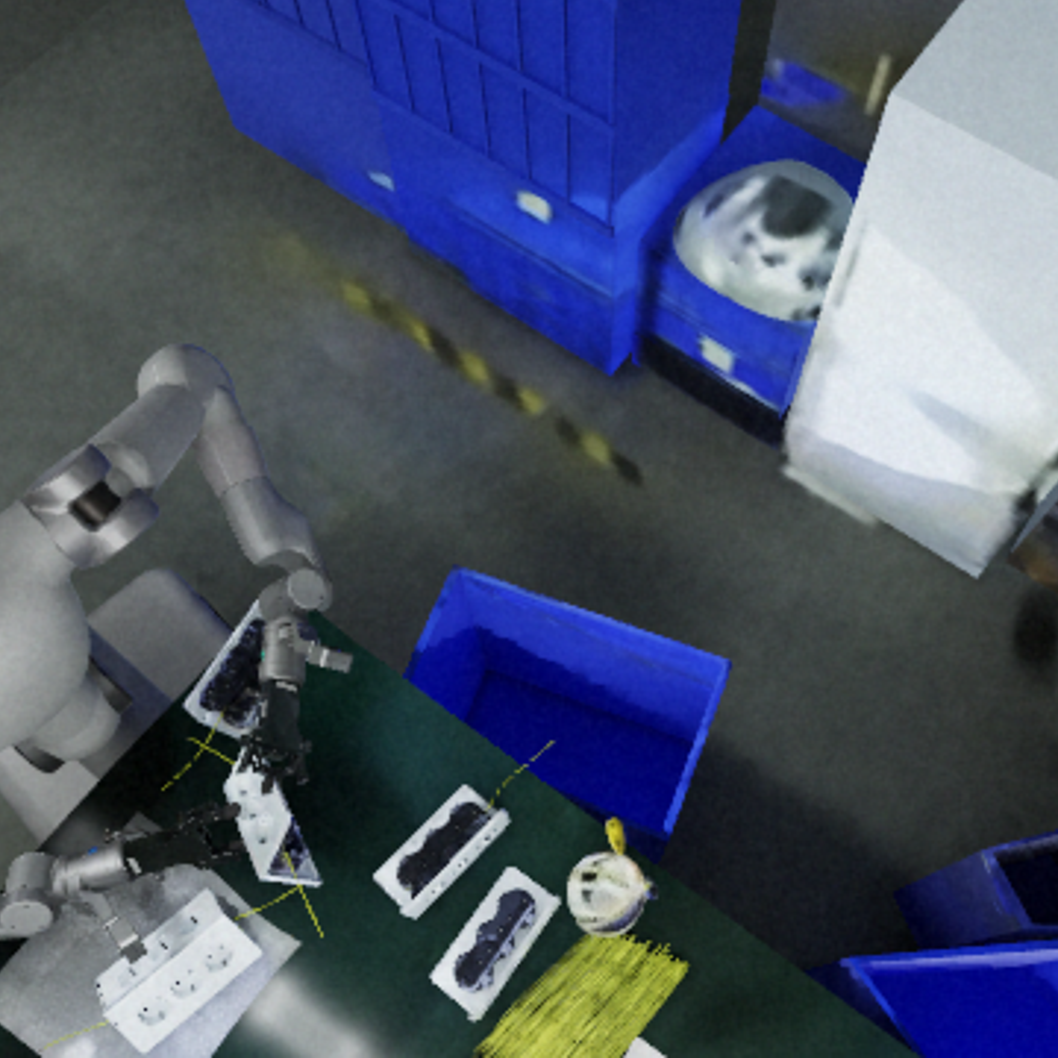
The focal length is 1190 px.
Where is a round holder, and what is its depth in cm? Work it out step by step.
Position in the image: (603, 889)
Opposite edges: (579, 923), (634, 862)
Span in pixels = √((634 - 579)² + (923 - 862)²) = 82 px
Real span ≈ 10.4 cm
Distance = focal length · real span / span in pixels = 1190 · 10.4 / 82 = 150.9 cm
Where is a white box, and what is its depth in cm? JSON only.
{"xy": [1000, 201], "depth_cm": 174.2}
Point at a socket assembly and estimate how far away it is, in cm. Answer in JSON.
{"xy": [512, 921], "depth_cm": 160.1}
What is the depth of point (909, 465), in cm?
245.7
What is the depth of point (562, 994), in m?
1.57
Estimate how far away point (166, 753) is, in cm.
170.6
